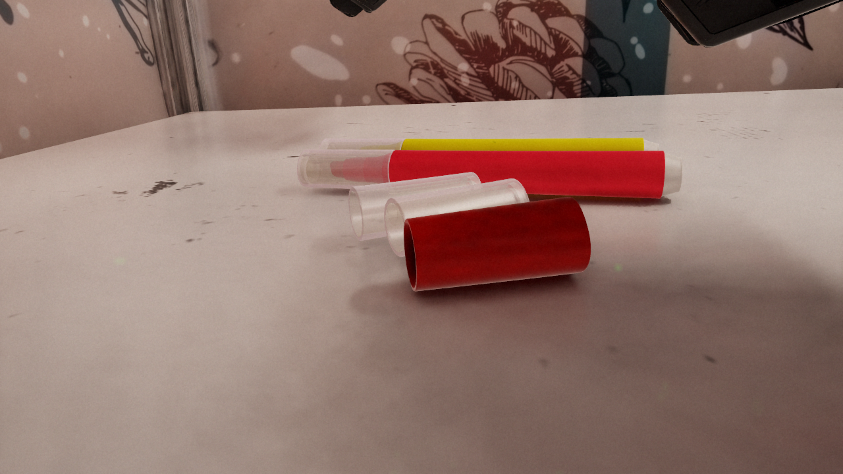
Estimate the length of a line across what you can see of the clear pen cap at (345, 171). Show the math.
True span ~ 1.5 cm
Endpoints: (345, 149), (345, 188)
Span in pixels = 188 - 149 = 39 px
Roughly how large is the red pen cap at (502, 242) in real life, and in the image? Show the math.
True span ~ 4.0 cm
Endpoints: (405, 255), (588, 232)
Span in pixels = sqrt((588 - 405)**2 + (255 - 232)**2) = 184 px
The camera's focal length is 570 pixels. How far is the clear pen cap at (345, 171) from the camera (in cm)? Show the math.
Distance from the camera = focal length * true span / span in pixels = 570 * 1.5 / 39 = 21.9 cm
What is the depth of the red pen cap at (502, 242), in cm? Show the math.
Distance from the camera = focal length * true span / span in pixels = 570 * 4.0 / 184 = 12.4 cm
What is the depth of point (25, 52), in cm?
42.4
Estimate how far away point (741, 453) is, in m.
0.07
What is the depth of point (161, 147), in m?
0.34
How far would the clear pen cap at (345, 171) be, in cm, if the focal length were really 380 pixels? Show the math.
Distance from the camera = focal length * true span / span in pixels = 380 * 1.5 / 39 = 14.6 cm
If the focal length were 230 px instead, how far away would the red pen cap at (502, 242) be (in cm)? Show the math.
Distance from the camera = focal length * true span / span in pixels = 230 * 4.0 / 184 = 5.0 cm
